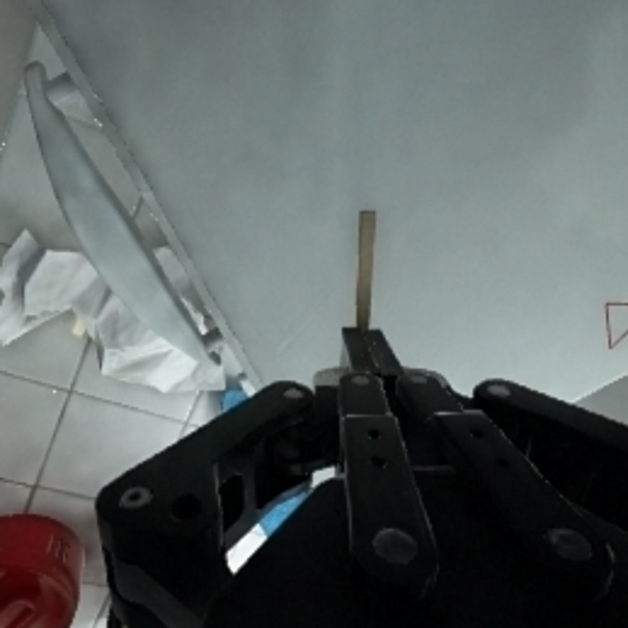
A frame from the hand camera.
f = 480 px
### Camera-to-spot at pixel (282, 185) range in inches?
7.8

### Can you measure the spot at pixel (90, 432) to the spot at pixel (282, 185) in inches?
13.6

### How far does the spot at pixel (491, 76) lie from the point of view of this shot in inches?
8.3

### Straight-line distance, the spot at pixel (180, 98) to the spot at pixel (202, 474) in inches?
5.7

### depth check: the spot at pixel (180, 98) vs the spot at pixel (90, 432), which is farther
spot at pixel (90, 432)

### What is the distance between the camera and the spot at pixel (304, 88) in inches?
7.4

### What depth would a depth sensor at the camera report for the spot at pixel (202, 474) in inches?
3.5

